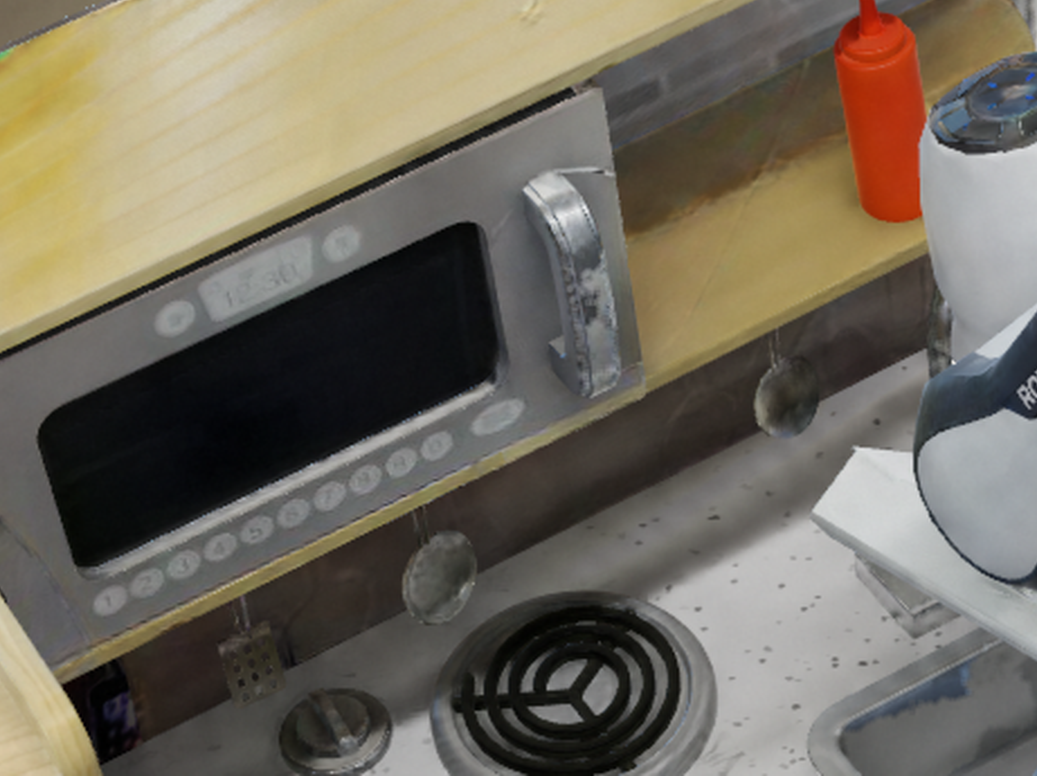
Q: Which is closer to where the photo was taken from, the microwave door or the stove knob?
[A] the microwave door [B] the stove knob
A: [A]
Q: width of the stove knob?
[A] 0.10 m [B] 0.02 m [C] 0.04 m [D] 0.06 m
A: [C]
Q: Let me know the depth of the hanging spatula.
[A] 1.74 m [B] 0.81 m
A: [A]
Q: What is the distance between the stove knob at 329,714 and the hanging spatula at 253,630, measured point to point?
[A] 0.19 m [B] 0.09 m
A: [B]
